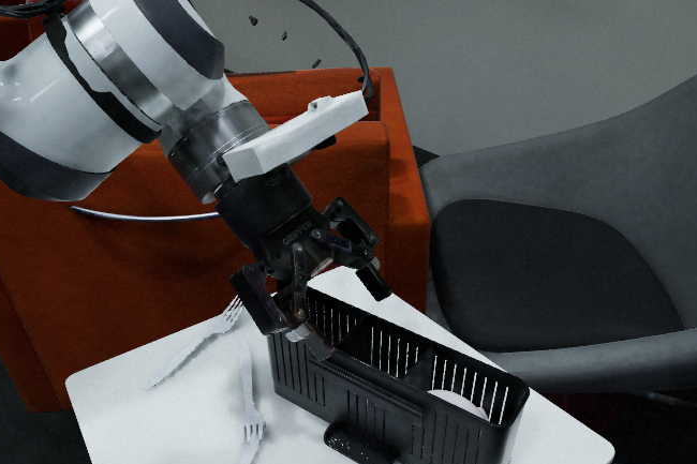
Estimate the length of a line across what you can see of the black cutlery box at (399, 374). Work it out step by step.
Physical size ≈ 10.8 cm
Endpoints: (371, 432), (420, 334)
Size in pixels = √((420 − 371)² + (432 − 334)²) = 110 px
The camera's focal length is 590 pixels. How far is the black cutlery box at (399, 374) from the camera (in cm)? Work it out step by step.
Depth = focal length × physical size ÷ size in pixels = 590 × 10.8 ÷ 110 = 57.9 cm
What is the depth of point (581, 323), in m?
1.064
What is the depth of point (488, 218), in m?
1.325
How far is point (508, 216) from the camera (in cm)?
133.3
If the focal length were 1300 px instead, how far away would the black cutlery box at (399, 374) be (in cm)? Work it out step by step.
Depth = focal length × physical size ÷ size in pixels = 1300 × 10.8 ÷ 110 = 127.6 cm
